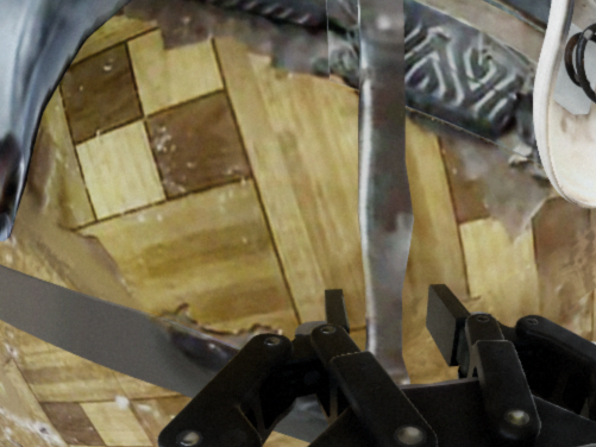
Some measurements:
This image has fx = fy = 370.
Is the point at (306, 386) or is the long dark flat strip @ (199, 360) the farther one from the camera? long dark flat strip @ (199, 360)
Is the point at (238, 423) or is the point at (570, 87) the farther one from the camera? point at (570, 87)
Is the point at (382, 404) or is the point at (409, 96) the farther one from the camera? point at (409, 96)
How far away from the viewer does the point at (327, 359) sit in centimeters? 10.4
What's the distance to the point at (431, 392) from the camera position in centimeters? 8.7
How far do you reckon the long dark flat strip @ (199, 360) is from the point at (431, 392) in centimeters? 14.9
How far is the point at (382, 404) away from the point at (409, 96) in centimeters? 13.8
